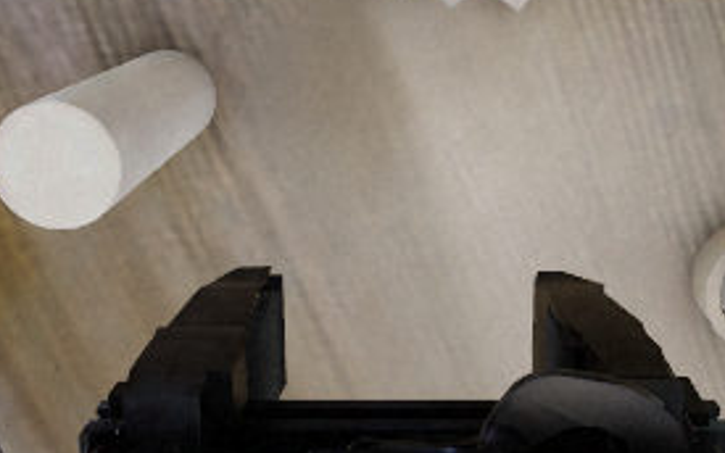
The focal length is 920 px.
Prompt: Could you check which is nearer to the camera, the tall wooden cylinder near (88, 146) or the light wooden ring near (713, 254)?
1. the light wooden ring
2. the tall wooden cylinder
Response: 2

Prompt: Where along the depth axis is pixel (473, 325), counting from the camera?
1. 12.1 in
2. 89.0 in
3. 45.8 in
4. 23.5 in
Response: 1

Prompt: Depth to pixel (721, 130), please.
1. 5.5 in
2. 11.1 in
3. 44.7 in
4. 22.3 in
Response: 2

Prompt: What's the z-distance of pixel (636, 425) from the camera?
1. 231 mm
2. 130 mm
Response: 2

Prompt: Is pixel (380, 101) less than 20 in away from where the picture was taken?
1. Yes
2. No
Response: 1

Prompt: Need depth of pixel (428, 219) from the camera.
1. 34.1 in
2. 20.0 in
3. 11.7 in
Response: 3

